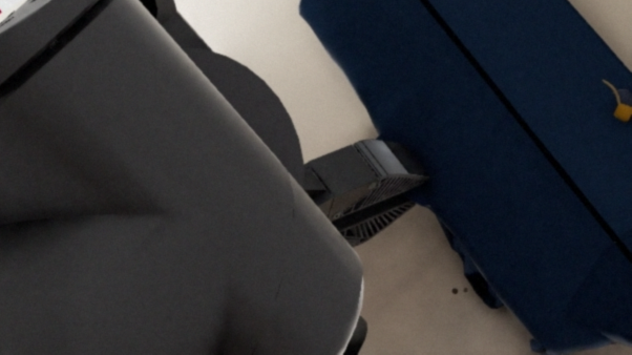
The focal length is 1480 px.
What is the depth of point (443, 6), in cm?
84.5
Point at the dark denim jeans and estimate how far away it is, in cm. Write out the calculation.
Location: (487, 68)
Opposite edges: (409, 198), (611, 50)
Size in the image = sqrt((611 - 409)^2 + (198 - 50)^2) = 250 px
Physical size: about 14.0 cm
Distance from the camera = focal length * physical size / size in the image = 1480 * 14.0 / 250 = 82.9 cm
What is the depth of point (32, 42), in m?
0.363
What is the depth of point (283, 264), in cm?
38.0
